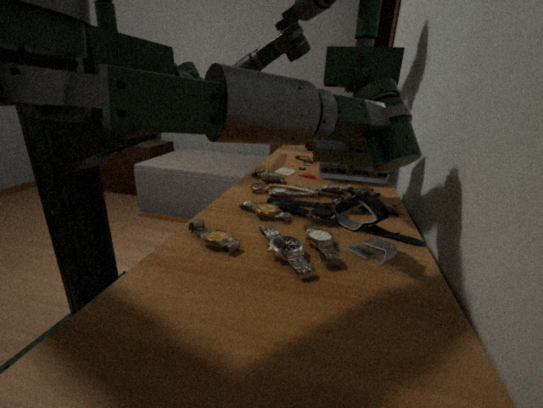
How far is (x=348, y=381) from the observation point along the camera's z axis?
20.5cm

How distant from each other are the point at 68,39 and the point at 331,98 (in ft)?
0.65

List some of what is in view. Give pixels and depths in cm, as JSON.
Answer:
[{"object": "silver chronograph", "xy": [287, 249], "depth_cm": 34.2}, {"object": "black digital watch", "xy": [359, 199], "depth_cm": 34.3}, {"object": "white dial watch", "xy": [317, 235], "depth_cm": 38.8}, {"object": "gold bezel watch", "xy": [268, 208], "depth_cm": 46.2}]

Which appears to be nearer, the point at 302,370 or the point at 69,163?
the point at 302,370

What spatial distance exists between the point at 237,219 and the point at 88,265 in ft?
2.46

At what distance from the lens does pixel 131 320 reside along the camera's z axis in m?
0.25

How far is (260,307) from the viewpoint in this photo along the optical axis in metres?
0.27

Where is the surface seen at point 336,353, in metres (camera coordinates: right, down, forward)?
(0.052, 0.120, 0.227)

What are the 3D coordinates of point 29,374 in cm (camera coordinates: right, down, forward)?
(-17.0, 11.9, 19.9)

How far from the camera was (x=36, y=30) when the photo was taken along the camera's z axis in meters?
0.14

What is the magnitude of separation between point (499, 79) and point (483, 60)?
0.06 m

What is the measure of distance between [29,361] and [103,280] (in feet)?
2.99

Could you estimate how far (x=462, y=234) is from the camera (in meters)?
0.30

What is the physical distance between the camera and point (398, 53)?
0.57 m

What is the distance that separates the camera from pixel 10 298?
1.43 metres

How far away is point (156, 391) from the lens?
19.2cm

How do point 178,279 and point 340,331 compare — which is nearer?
point 340,331

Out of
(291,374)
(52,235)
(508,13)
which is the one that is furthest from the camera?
(52,235)
